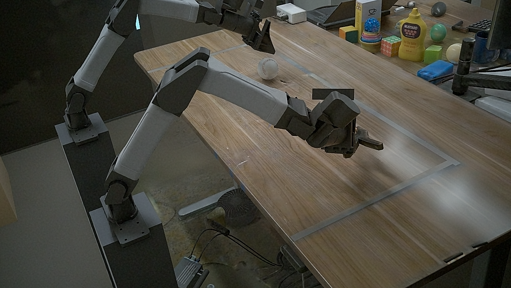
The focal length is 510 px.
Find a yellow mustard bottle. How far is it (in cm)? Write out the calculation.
Position in the image: (410, 51)
Opposite edges: (410, 61), (415, 8)
Span in pixels = sqrt((415 - 410)**2 + (61 - 8)**2) = 53 px
Actual span ~ 19.3 cm
Distance = focal length * actual span / span in pixels = 510 * 19.3 / 53 = 185.7 cm
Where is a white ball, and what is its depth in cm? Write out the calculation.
Position in the image: (266, 68)
Opposite edges: (268, 57), (268, 79)
Span in pixels = 79 - 57 = 22 px
Actual span ~ 7.3 cm
Distance = focal length * actual span / span in pixels = 510 * 7.3 / 22 = 169.2 cm
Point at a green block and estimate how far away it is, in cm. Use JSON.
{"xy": [431, 54], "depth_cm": 184.0}
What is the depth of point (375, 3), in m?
2.007
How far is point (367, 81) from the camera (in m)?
1.680
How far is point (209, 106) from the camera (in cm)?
163.4
